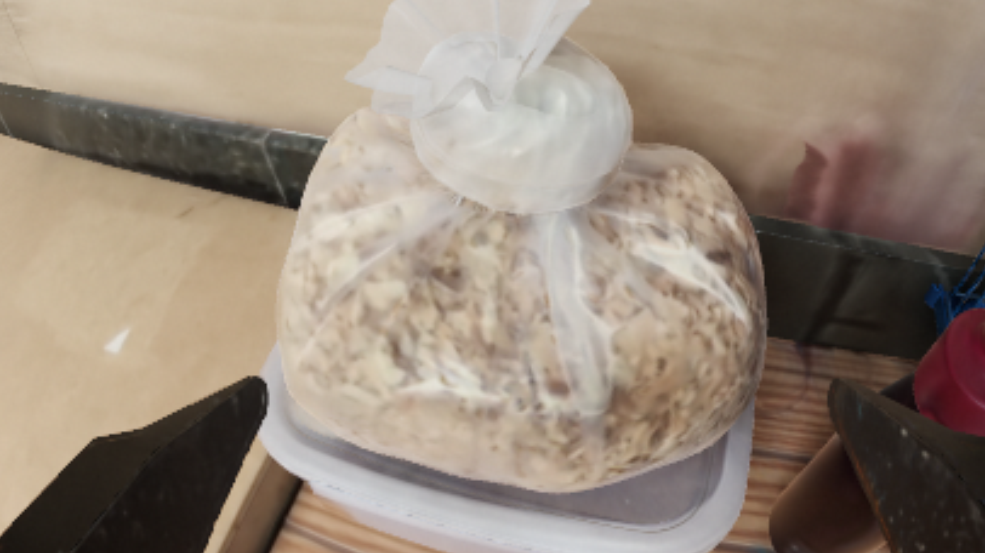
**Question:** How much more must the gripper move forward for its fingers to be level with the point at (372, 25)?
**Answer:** Looks like 27.7 cm.

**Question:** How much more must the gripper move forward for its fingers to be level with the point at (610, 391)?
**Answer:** Looks like 9.3 cm.

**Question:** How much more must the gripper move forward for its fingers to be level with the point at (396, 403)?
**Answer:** Looks like 8.7 cm.

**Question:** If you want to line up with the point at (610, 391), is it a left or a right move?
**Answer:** Going by the photo, right.

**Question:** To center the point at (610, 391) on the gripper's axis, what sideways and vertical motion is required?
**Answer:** Shift 2.2 cm right and 6.4 cm down.

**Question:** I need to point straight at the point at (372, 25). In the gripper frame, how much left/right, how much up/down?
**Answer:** It's 11.0 cm left and 7.1 cm up in the gripper's frame.

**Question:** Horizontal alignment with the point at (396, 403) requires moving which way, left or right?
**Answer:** Left, I think.

